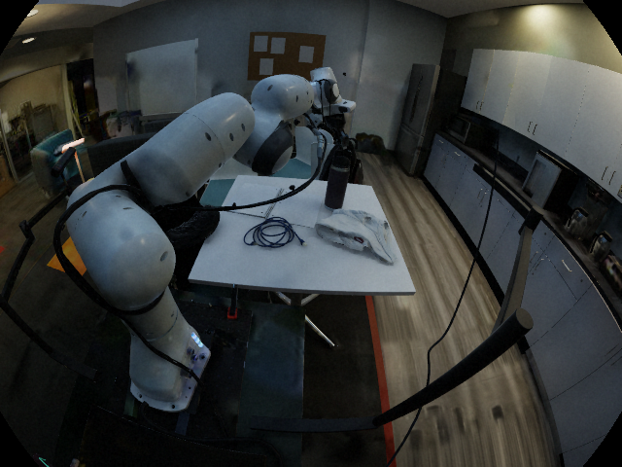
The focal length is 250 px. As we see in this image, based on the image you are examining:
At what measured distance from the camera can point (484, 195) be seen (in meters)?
1.921

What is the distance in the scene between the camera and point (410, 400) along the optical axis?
28.6cm

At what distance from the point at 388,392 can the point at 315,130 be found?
1.314 meters

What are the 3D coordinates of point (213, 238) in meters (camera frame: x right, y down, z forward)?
(-0.367, 0.020, 0.878)

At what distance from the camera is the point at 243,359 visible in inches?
19.68

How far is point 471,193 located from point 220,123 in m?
2.597

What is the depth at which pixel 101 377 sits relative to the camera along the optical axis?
37.2 centimetres

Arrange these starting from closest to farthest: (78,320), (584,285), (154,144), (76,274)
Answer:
(76,274)
(154,144)
(584,285)
(78,320)

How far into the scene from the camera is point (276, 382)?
0.478 m

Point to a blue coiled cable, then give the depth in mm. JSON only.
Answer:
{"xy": [263, 223], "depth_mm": 951}

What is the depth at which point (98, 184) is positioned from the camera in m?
0.241

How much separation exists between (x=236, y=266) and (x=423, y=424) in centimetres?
124.9

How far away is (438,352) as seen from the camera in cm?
130.3

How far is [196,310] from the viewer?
58.0 centimetres

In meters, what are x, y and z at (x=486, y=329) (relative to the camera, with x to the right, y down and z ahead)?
(1.324, 0.723, 1.436)

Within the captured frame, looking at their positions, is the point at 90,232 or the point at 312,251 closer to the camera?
the point at 90,232

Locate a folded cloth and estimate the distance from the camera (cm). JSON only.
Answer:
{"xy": [369, 231], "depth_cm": 91.6}

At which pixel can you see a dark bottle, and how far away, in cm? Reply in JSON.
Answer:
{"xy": [339, 180], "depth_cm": 99.7}

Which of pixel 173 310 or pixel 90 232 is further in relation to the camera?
pixel 173 310

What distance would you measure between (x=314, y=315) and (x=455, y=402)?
1.048 m
